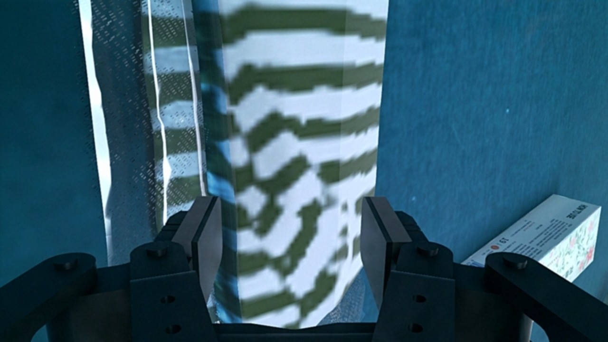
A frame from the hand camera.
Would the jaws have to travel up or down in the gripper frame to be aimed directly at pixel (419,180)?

Move down.

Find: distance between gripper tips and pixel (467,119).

That's about 0.228 m.

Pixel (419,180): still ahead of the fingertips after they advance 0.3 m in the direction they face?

No

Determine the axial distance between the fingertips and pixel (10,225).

It's 0.013 m.

